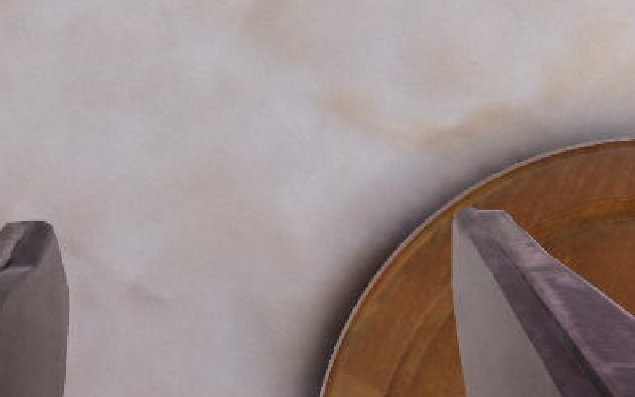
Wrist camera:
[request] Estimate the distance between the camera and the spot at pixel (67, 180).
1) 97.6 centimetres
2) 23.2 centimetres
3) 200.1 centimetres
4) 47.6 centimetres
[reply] 2)
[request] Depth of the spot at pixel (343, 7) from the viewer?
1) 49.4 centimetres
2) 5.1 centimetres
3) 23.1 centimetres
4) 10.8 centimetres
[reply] 3)
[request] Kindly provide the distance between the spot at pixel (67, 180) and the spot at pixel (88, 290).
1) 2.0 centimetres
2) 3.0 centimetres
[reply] 1)
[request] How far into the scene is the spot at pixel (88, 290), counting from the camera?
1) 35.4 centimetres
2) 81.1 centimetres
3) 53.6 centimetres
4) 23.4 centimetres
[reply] 4)
